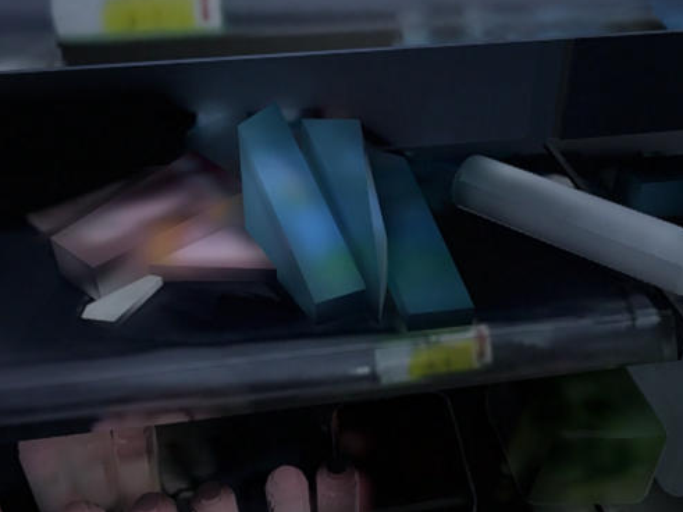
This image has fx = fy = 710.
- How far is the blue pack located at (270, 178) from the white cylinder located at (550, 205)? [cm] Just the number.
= 24.3
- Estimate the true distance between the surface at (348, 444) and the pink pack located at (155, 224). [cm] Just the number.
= 32.8
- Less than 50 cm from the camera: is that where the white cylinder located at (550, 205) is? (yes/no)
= no
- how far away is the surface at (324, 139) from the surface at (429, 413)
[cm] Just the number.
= 35.7
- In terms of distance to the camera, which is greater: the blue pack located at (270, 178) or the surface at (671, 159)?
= surface at (671, 159)
